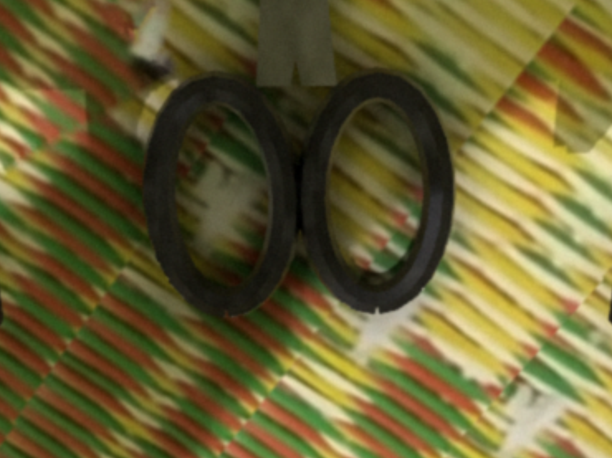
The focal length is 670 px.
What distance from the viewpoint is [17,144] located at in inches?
4.80

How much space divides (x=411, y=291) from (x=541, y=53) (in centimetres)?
4.9

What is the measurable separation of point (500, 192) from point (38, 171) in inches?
3.38

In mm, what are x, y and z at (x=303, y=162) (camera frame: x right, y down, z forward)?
(0, -12, 117)

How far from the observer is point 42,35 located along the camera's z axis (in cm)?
11.7

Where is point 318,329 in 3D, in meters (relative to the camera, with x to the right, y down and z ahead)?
(0.002, 0.020, 0.131)

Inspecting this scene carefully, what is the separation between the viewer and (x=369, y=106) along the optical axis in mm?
120

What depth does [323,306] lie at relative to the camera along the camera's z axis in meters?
0.13

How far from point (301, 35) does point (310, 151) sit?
0.064 ft

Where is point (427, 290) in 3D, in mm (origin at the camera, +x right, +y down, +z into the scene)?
(24, 12, 129)

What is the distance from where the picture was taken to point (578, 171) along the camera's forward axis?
123 millimetres

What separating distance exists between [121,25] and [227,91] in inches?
0.90

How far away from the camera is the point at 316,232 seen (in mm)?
119

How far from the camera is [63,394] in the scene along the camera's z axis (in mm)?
135

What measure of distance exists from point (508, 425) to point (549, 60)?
0.07 m

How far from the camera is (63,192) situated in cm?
12.4

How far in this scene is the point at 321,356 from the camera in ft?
0.44

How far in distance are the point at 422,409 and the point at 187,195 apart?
0.06 m
